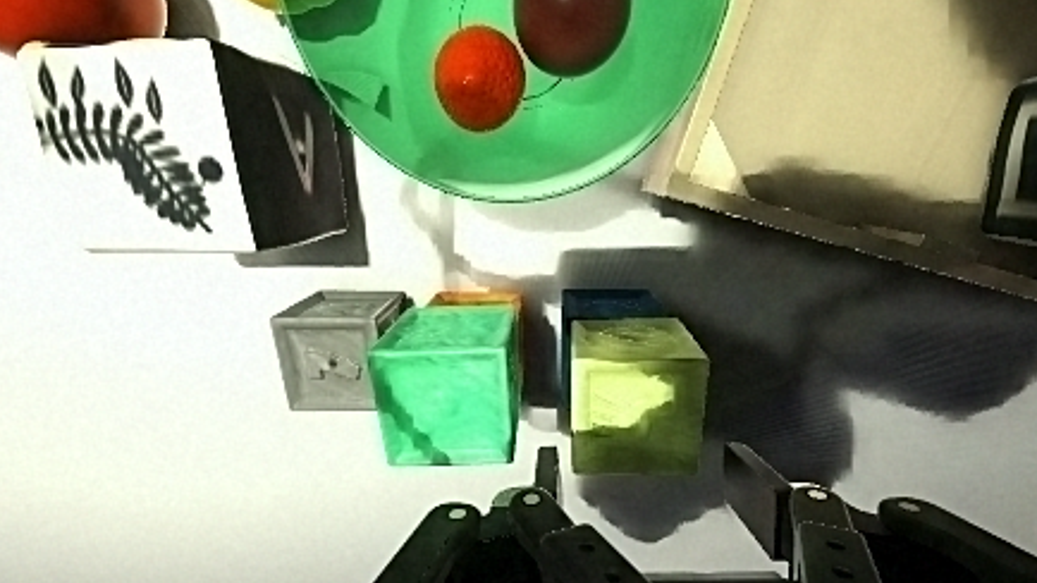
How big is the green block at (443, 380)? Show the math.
Physical span ≈ 7.4 cm
Opposite edges: (443, 305), (443, 465)
Apparent span = 465 − 305 = 160 px
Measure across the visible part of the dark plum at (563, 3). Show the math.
Physical span ≈ 5.1 cm
Opposite edges: (511, 3), (633, 3)
Apparent span = 633 − 511 = 122 px
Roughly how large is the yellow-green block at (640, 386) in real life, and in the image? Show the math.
Physical span ≈ 7.3 cm
Opposite edges: (640, 318), (640, 475)
Apparent span = 475 − 318 = 157 px
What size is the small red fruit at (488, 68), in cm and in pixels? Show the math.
Physical span ≈ 4.2 cm
Opposite edges: (445, 112), (513, 44)
Apparent span = √((513 − 445)² + (112 − 44)²) = 96 px
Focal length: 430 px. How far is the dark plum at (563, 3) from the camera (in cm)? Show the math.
Depth = focal length × physical span / apparent span = 430 × 5.1 / 122 = 18.0 cm
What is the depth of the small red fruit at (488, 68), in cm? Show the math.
Depth = focal length × physical span / apparent span = 430 × 4.2 / 96 = 18.8 cm
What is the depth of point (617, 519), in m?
0.328
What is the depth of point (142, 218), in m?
0.170
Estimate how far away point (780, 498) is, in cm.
11.9
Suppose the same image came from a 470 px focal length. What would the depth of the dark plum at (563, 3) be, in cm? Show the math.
Depth = focal length × physical span / apparent span = 470 × 5.1 / 122 = 19.6 cm
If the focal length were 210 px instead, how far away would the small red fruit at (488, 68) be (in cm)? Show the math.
Depth = focal length × physical span / apparent span = 210 × 4.2 / 96 = 9.2 cm
